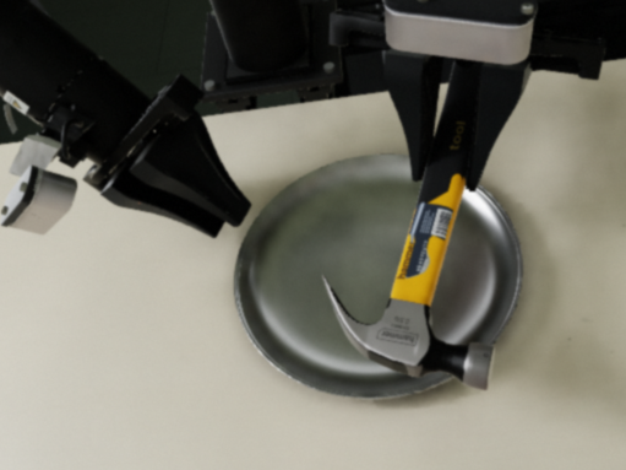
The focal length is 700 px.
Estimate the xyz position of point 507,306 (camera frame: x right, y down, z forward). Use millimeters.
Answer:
(126, 46, 452)

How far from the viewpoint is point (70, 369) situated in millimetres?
498

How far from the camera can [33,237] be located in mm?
577

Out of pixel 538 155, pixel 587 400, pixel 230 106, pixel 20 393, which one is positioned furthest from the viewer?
pixel 230 106

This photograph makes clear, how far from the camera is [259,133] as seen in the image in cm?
60.3

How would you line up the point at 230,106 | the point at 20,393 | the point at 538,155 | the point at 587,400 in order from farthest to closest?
the point at 230,106
the point at 538,155
the point at 20,393
the point at 587,400

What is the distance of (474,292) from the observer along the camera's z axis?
1.554 ft

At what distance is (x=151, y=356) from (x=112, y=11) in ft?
5.957

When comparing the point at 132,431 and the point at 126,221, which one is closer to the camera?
the point at 132,431

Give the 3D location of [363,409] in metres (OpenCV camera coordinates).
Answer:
(0.032, 0.109, 0.443)

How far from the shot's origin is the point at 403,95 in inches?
16.27

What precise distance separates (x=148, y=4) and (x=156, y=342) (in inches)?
70.17

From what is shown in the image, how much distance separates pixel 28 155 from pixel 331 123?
0.253 meters

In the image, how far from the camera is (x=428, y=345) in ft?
1.205

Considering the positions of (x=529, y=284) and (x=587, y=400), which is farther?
(x=529, y=284)

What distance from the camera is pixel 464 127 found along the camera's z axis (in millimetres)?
450

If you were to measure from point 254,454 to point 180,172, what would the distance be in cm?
18.5

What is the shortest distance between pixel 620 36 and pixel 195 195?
0.691 metres

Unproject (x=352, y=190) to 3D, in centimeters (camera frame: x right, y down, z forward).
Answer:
(3.0, -3.4, 54.3)

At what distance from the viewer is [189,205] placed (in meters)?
0.516

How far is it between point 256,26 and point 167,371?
27.6cm

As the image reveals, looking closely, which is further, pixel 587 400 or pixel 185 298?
pixel 185 298

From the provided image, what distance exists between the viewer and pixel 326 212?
53.7cm
